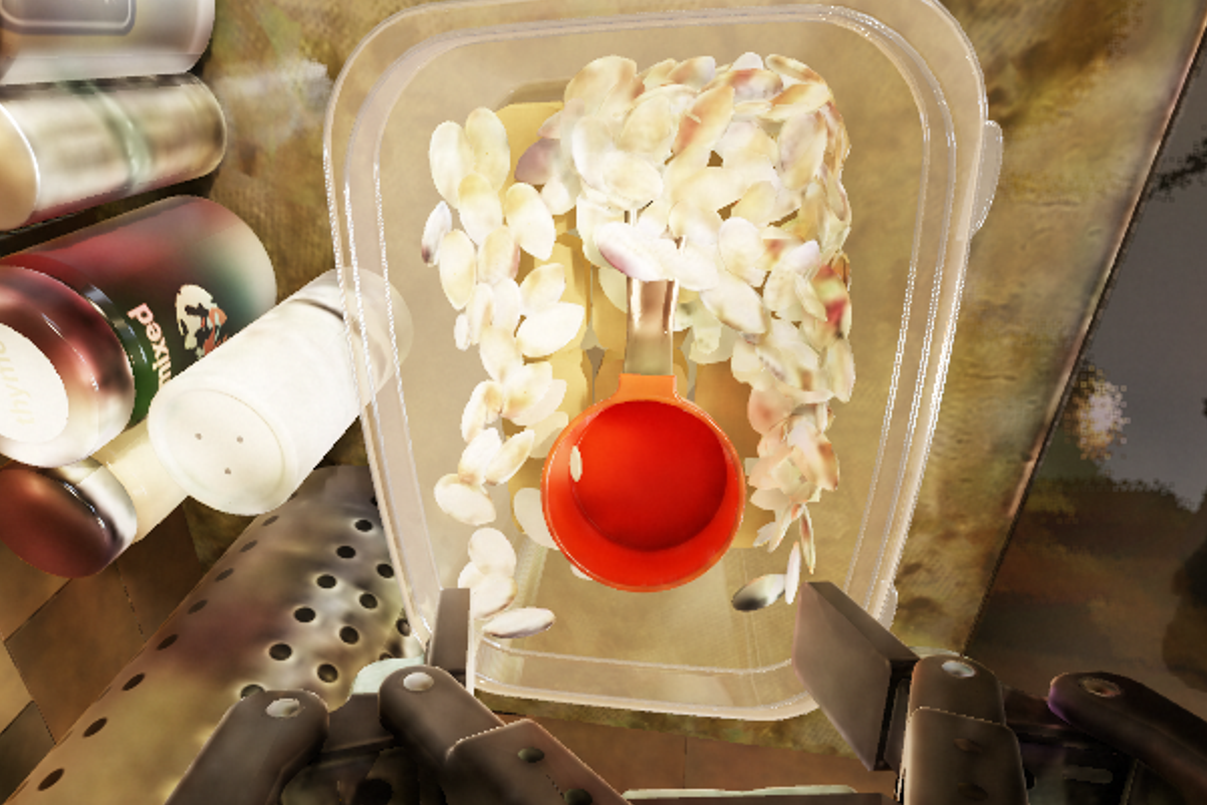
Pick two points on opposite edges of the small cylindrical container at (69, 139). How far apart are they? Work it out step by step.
True size ≈ 2.9 cm
Edges: (64, 80), (69, 212)
Size in the image = √((69 - 64)² + (212 - 80)²) = 132 px
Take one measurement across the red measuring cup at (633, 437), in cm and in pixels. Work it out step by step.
True size ≈ 4.4 cm
Edges: (542, 469), (706, 412)
Size in the image = √((706 - 542)² + (469 - 412)²) = 174 px
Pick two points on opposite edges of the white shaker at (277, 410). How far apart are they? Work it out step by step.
True size ≈ 3.7 cm
Edges: (228, 339), (316, 465)
Size in the image = √((316 - 228)² + (465 - 339)²) = 154 px
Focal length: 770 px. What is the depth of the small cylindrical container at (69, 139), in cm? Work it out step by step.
Depth = focal length · true size / size in the image = 770 · 2.9 / 132 = 16.9 cm
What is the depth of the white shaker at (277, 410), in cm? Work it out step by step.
Depth = focal length · true size / size in the image = 770 · 3.7 / 154 = 18.5 cm
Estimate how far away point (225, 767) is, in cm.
9.4
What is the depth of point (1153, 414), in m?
0.22
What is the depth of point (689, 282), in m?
0.19
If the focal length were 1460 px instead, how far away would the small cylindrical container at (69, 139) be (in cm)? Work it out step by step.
Depth = focal length · true size / size in the image = 1460 · 2.9 / 132 = 32.1 cm
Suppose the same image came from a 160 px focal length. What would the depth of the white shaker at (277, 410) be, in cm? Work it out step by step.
Depth = focal length · true size / size in the image = 160 · 3.7 / 154 = 3.8 cm
